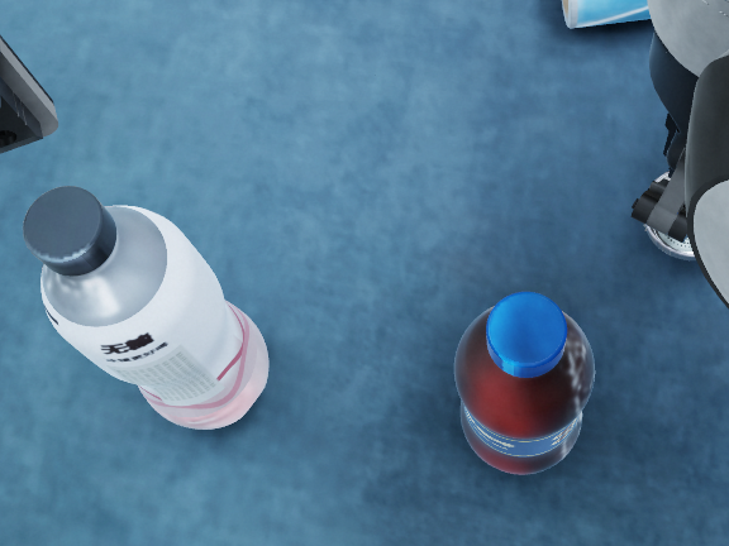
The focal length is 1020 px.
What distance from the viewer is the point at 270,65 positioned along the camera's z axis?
2.049 feet

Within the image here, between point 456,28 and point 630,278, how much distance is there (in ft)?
0.619

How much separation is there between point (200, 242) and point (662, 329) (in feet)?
0.857

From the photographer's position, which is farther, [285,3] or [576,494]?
[285,3]

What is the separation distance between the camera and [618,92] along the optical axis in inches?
23.12

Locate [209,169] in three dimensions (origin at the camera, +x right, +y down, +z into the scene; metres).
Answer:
(-0.092, -0.061, 0.604)

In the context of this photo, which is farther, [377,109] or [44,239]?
[377,109]

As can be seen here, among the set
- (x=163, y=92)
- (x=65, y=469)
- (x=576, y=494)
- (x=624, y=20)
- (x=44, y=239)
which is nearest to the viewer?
(x=44, y=239)

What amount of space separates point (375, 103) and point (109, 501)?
0.271 meters

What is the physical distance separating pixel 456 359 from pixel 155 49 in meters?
0.324

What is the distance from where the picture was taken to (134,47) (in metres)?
0.642

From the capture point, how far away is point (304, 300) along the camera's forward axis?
1.858 ft

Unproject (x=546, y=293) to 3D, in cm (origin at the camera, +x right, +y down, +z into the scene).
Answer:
(9.8, 1.1, 55.0)

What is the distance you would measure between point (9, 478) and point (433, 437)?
0.230 metres

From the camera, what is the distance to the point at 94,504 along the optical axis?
540 mm

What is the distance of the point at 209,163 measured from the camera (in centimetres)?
60.5

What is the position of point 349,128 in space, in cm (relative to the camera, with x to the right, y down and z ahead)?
(-0.9, -8.6, 60.2)

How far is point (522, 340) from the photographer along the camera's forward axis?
37.6 cm

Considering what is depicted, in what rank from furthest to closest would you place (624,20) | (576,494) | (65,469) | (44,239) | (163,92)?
(163,92) → (624,20) → (65,469) → (576,494) → (44,239)

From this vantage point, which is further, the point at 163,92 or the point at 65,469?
the point at 163,92

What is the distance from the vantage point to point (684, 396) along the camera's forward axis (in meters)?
0.521

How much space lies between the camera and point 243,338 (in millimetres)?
497

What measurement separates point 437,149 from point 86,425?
25.0 centimetres
